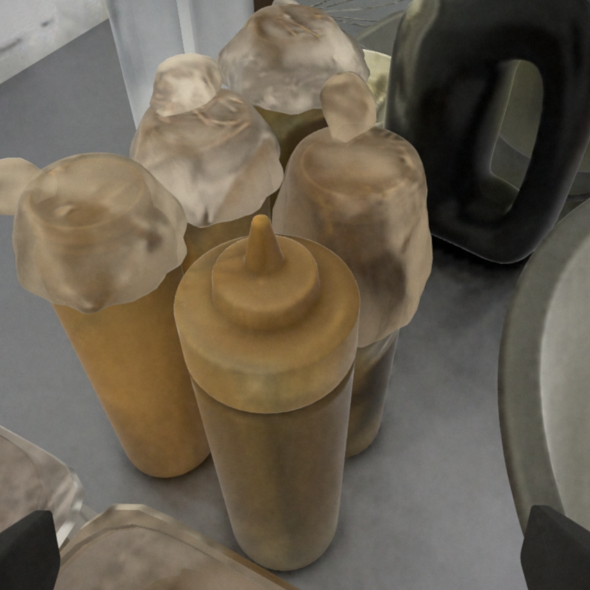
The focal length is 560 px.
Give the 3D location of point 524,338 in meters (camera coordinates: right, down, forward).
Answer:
(0.090, 0.017, 0.221)

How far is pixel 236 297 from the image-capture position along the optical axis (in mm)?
155

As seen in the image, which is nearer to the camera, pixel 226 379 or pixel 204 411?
pixel 226 379

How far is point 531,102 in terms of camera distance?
0.453m

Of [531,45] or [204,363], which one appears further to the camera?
[531,45]

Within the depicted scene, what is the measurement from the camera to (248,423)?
174 millimetres

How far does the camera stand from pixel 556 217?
408mm

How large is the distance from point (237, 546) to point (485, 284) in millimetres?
254

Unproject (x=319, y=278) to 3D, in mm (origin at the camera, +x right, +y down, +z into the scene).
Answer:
(8, -5, 173)

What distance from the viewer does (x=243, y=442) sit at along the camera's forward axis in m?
0.185

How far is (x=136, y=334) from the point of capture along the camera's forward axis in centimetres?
22.4

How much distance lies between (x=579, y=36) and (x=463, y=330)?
0.618 ft

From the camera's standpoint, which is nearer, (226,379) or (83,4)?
(226,379)

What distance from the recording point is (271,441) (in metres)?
0.181

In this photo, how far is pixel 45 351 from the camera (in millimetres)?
379

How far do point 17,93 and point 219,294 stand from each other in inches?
23.06

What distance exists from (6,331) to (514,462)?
0.344m
